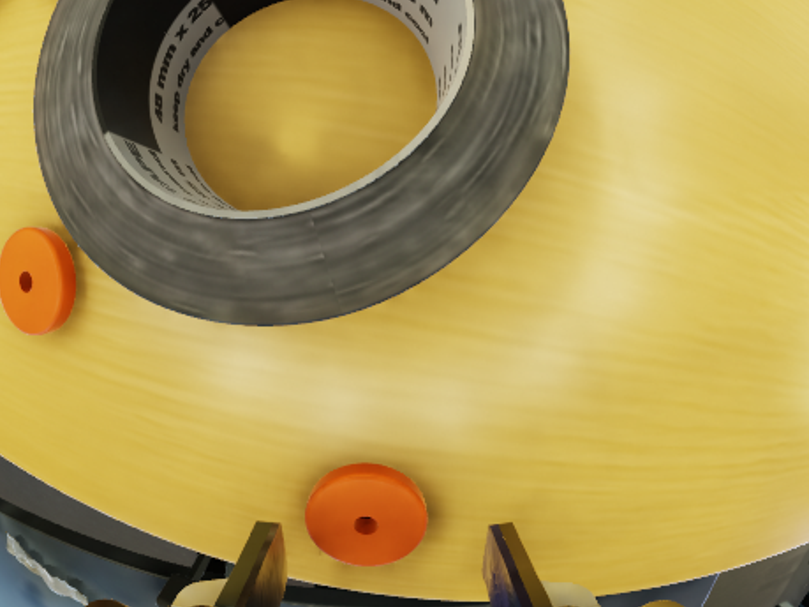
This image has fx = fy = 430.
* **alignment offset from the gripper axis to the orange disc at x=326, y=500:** 1.7 centimeters to the left, then 1.2 centimeters up
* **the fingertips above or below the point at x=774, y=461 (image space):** below
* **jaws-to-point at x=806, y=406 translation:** 20.1 centimeters to the right, then 1.3 centimeters up, then 1.8 centimeters forward
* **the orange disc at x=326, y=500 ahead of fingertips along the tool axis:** 0.6 centimeters
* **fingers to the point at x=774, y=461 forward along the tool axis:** 1.8 centimeters
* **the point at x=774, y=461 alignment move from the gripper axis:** 18.2 centimeters to the right, then 1.1 centimeters down
